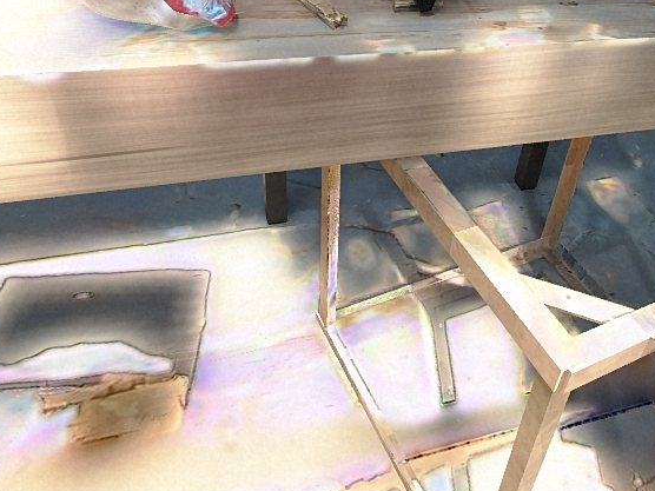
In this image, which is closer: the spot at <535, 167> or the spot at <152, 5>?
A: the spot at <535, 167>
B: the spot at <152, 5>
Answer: B
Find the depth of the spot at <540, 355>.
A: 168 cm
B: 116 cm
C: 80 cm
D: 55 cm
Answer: D
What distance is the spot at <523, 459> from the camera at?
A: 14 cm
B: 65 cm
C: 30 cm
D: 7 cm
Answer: B
